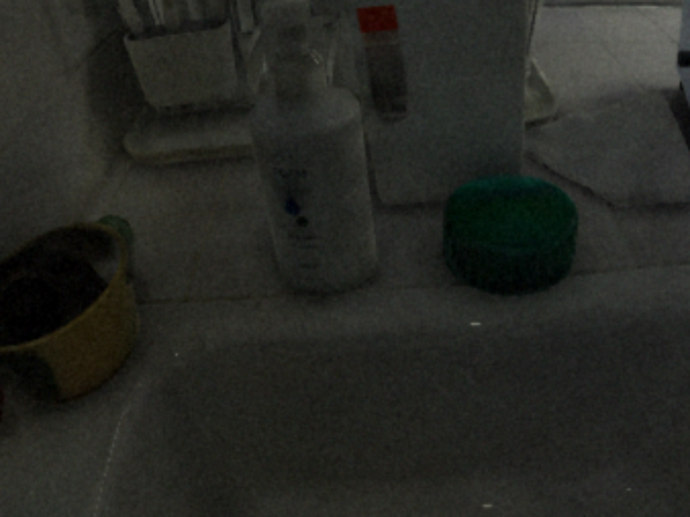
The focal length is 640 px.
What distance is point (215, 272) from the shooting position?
0.483 meters

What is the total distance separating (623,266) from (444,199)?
0.515 ft

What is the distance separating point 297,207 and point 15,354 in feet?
0.650

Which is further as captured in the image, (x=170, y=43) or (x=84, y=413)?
(x=170, y=43)

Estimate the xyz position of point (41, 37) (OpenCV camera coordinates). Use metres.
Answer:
(-0.267, -0.188, 0.491)

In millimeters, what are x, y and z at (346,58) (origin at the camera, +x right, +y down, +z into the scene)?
(0, -209, 643)

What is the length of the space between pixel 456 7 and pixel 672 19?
2.006 ft

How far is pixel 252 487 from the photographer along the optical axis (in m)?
0.522

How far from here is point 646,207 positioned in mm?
482

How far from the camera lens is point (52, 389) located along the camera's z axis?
0.372 metres

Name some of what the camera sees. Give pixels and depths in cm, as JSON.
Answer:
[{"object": "yellow container", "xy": [54, 327], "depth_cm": 38.4}, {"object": "white soap bottle", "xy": [297, 158], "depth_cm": 37.5}, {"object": "green lid", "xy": [521, 225], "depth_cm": 41.9}, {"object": "grey cloth", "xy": [646, 146], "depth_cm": 48.7}]

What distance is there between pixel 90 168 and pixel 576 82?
0.532 metres

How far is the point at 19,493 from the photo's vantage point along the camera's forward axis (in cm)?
33.8

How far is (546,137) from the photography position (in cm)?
55.5

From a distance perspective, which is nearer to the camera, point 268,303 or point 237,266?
point 268,303

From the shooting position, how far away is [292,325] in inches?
16.87

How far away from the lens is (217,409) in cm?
45.8
